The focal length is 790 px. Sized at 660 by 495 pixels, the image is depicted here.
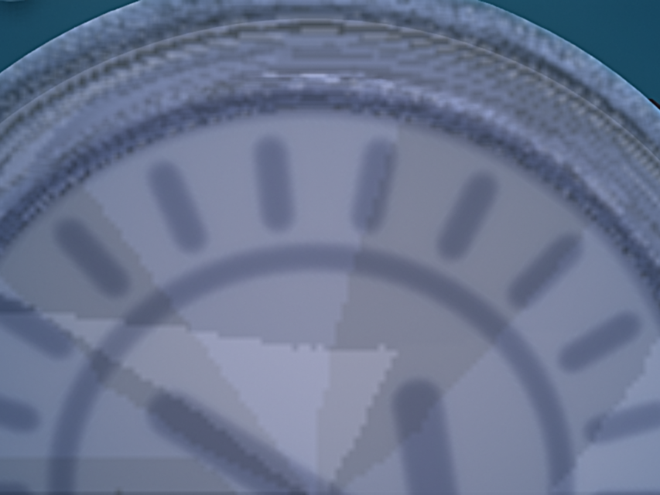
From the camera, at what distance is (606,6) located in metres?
0.134

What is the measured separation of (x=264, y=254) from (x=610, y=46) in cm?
12.0

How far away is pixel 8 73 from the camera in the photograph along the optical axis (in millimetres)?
32

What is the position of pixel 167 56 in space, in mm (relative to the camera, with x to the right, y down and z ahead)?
(-6, -7, 31)

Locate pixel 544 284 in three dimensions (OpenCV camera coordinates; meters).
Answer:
(0.009, 0.002, 0.033)

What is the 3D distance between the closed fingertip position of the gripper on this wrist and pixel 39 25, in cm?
8.4

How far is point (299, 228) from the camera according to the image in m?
0.033

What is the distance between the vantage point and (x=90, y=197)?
3.2 cm

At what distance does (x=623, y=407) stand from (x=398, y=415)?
0.033 feet

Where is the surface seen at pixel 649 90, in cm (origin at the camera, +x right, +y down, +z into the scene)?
(5.6, -2.8, 13.7)

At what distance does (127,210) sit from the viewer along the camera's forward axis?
0.032 metres

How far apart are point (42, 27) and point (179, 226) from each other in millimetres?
114

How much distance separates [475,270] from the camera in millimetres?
33

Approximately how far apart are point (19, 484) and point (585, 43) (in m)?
0.124

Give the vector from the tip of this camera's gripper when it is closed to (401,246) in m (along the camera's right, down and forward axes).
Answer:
(0.004, 0.002, -0.040)

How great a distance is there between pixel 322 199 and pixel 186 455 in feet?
0.042

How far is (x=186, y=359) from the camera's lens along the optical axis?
34mm

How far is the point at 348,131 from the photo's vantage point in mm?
32

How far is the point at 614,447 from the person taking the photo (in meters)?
0.035

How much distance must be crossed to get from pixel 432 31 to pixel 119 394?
0.020m

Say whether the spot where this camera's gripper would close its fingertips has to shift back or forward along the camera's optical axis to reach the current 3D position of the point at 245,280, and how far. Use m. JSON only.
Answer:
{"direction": "back", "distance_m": 0.040}
